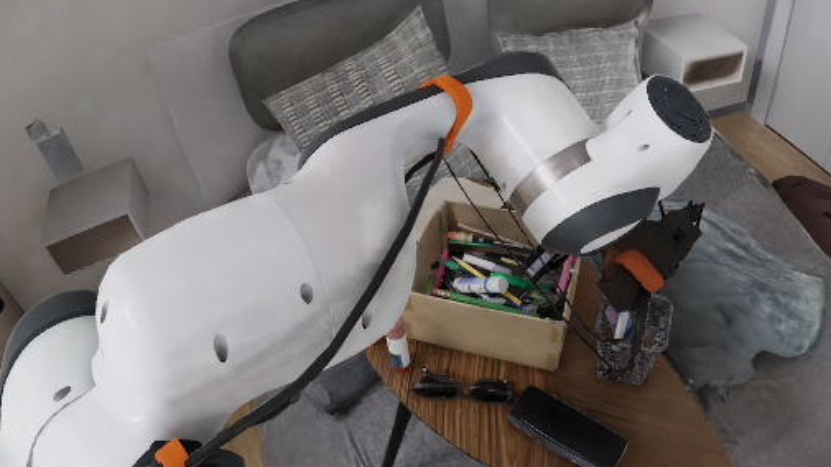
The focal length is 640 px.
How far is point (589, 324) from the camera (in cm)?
96.0
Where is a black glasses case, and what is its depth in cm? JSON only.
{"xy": [591, 444], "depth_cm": 78.5}
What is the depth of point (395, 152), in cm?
40.1
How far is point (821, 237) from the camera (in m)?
2.264
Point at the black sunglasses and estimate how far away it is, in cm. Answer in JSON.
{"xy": [428, 390], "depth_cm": 88.1}
